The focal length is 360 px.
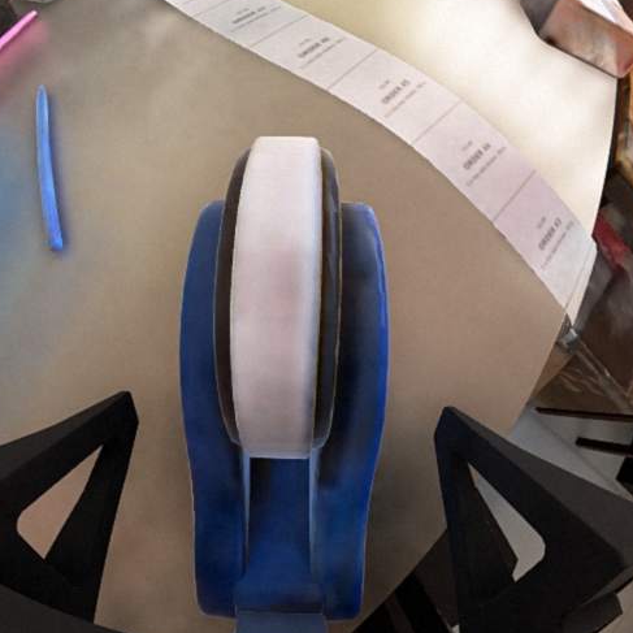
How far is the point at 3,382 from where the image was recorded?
13.8 cm

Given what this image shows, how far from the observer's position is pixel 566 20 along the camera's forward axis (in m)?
0.172

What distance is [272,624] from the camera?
0.077 m

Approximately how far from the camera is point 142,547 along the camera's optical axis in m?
0.132

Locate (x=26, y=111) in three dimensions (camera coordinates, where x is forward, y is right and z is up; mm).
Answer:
(164, -199, 145)

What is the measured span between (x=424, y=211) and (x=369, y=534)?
153 mm

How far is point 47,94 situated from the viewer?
0.167m

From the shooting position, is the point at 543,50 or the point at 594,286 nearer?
the point at 543,50

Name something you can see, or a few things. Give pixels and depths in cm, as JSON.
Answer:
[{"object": "small package", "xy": [558, 17], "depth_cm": 17.4}, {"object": "blue tape dispenser", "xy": [284, 554], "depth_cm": 10.0}, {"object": "dark brown container", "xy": [9, 18], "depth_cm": 17.1}, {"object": "blue pen", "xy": [44, 147], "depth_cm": 15.3}]

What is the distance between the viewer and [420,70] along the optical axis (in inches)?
7.22

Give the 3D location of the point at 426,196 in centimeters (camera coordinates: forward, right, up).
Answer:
(16.8, 5.6, 5.9)

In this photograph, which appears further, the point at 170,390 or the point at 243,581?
the point at 170,390

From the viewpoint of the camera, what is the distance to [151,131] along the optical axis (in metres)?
0.165

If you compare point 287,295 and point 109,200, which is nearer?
point 287,295

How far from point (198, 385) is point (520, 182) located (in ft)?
0.636

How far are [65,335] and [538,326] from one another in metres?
0.236

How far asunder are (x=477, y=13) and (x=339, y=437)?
32.8cm

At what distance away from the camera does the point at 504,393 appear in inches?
6.11
